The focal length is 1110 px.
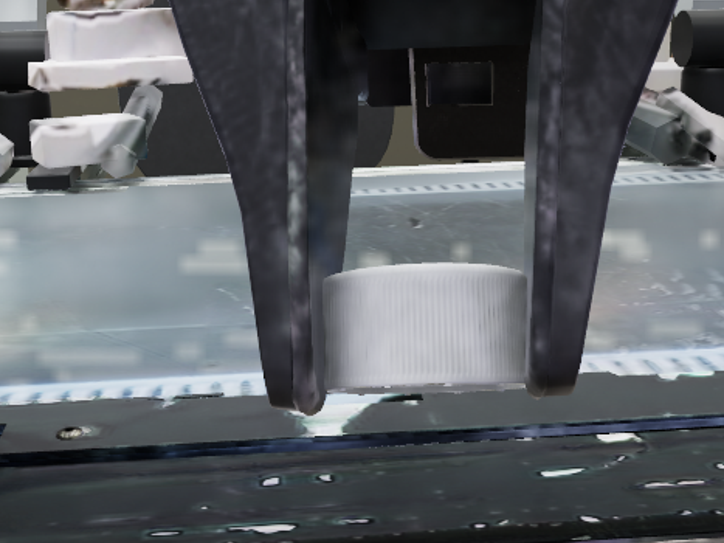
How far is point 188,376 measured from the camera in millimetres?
421

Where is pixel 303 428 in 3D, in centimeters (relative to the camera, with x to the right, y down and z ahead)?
(-1.9, 5.2, 36.5)

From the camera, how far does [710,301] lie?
503mm

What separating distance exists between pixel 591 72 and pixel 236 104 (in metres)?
0.046

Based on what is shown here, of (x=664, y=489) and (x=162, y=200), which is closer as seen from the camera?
(x=664, y=489)

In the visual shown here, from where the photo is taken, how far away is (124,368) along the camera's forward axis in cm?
43.1

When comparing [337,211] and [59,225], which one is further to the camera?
[59,225]

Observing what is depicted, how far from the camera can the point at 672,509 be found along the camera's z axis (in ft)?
1.037

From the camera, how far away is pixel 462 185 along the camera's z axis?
79.2 cm

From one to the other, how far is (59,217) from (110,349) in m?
0.283

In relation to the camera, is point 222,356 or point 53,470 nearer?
point 53,470

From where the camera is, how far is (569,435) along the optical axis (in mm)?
374

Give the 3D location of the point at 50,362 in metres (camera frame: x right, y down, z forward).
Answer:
(-0.124, 0.036, 0.440)

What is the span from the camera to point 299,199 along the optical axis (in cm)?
14.2

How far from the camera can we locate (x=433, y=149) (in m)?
0.285

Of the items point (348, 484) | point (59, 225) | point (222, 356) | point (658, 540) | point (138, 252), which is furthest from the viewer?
point (59, 225)

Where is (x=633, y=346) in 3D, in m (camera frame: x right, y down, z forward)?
(0.108, 0.030, 0.445)

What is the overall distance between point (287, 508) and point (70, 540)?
6.1 cm

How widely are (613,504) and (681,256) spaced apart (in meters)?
0.289

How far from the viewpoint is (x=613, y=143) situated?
0.453 ft

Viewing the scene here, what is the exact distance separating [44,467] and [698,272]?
0.341 meters

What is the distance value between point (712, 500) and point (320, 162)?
214 millimetres

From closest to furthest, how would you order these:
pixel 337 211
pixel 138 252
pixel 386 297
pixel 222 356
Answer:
pixel 386 297, pixel 337 211, pixel 222 356, pixel 138 252
